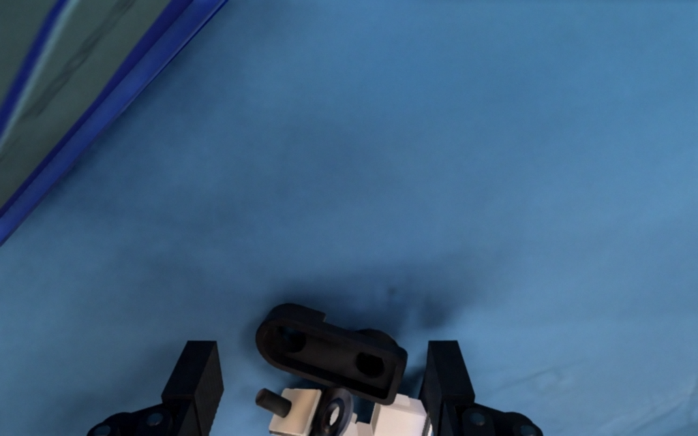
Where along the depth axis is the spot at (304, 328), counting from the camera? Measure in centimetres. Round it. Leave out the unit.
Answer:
13
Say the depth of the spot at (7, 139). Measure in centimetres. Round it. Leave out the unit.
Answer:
5
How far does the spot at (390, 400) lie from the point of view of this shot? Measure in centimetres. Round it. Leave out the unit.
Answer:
14
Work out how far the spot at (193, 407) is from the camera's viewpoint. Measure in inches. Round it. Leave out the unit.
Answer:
4
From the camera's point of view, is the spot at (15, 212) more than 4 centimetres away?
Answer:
yes
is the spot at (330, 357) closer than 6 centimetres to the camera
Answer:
no
